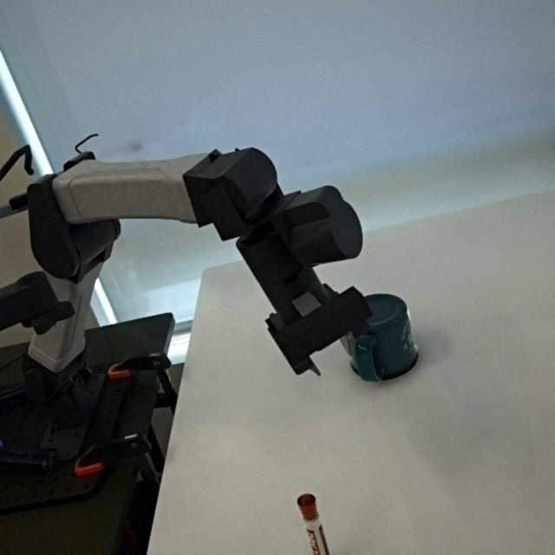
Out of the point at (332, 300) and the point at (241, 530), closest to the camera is the point at (332, 300).
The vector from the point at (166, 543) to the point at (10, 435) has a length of thirty-seven centimetres.
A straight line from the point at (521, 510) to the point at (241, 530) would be thirty-two centimetres long.
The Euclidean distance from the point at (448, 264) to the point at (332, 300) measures sixty-four centimetres.
